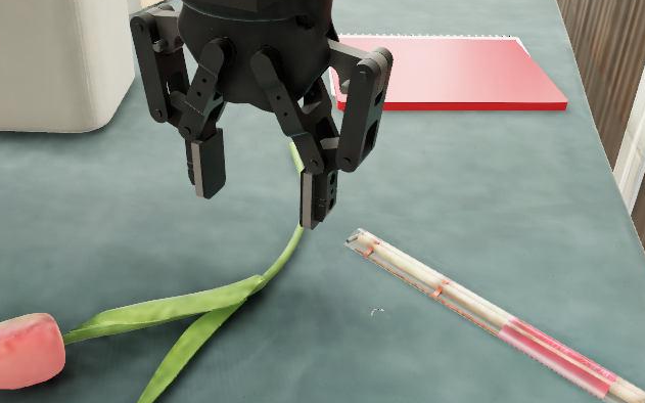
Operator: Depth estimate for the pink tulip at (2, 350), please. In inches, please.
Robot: 13.5
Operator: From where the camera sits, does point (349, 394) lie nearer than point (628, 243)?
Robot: yep
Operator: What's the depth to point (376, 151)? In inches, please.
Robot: 22.5
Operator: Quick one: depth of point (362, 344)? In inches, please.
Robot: 15.4
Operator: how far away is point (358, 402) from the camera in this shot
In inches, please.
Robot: 14.1
